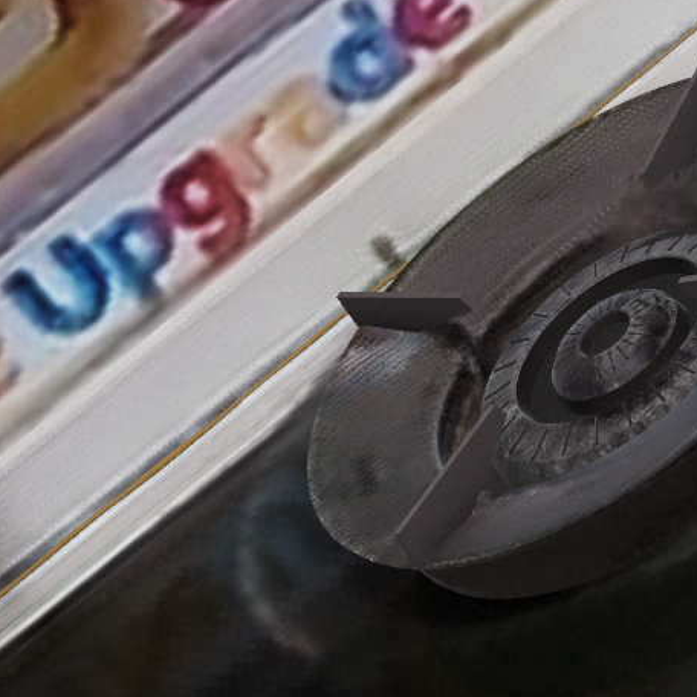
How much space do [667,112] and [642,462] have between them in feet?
0.715

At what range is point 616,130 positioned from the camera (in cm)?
213.1

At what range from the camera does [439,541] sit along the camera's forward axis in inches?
78.24

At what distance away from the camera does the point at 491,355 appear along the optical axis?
2122 mm

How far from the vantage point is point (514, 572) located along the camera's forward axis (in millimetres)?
2004

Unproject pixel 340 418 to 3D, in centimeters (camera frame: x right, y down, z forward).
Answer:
(-0.3, 2.7, 210.0)

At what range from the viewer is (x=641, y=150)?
211.5cm

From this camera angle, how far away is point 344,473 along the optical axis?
6.789 feet

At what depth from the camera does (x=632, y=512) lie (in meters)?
1.976

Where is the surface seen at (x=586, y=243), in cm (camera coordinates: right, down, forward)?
(9.4, -4.1, 212.3)

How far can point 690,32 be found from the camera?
2237 millimetres

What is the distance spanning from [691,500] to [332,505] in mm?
158

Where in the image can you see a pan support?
(602, 191)
